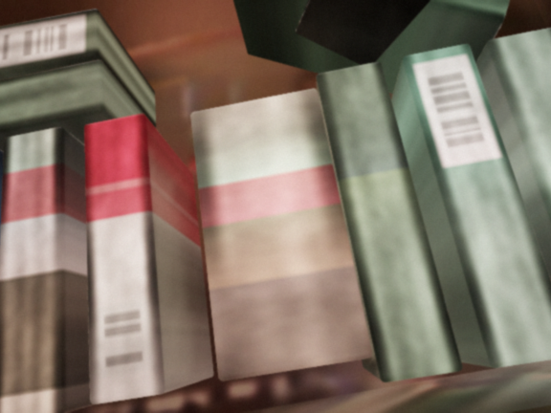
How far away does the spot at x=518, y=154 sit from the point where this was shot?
Around 12.3 cm.
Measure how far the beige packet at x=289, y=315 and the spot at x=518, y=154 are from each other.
Around 7.8 cm.
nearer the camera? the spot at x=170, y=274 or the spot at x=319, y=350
The spot at x=319, y=350.
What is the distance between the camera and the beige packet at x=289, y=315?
Around 11.5 cm.
